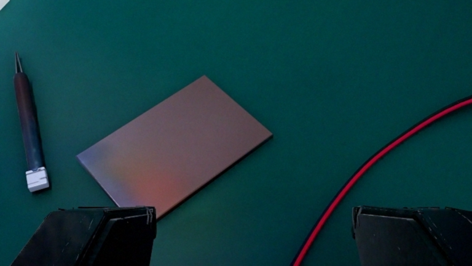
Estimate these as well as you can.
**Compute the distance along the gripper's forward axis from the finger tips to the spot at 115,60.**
25.4 centimetres.

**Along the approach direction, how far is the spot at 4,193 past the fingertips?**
17.7 centimetres.

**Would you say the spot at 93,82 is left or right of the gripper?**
Left.

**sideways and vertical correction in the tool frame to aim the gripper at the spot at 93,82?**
9.0 centimetres to the left, 2.3 centimetres down.

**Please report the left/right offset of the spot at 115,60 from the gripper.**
7.8 centimetres to the left.

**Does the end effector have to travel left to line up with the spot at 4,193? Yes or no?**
Yes.

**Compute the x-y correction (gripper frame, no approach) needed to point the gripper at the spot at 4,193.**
12.4 centimetres to the left, 6.9 centimetres down.

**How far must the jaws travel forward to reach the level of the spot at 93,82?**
23.9 centimetres.

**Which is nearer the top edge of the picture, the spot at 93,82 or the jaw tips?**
The spot at 93,82.

